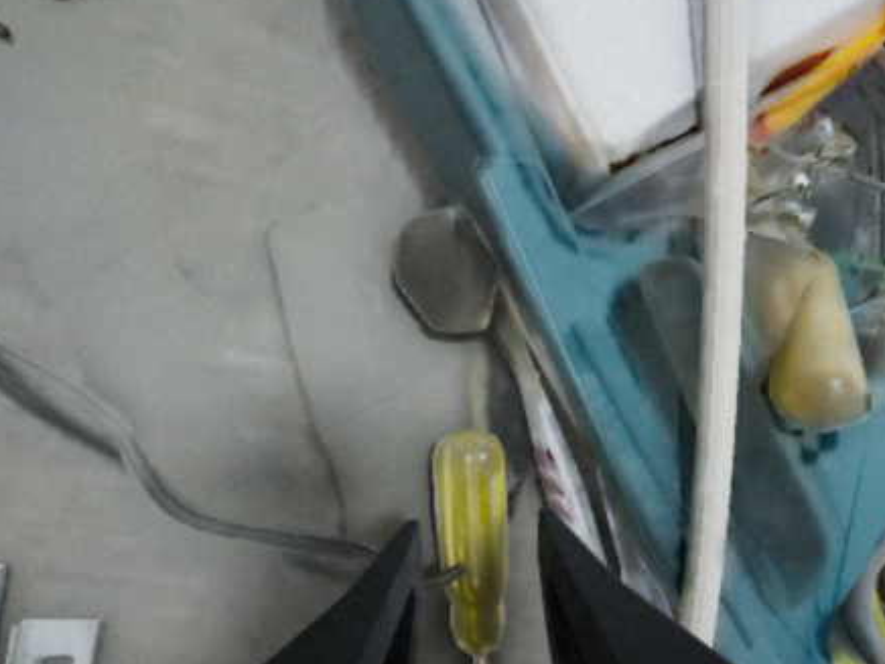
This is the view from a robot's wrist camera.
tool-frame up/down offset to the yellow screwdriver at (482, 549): 1cm down
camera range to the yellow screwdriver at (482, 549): 12cm
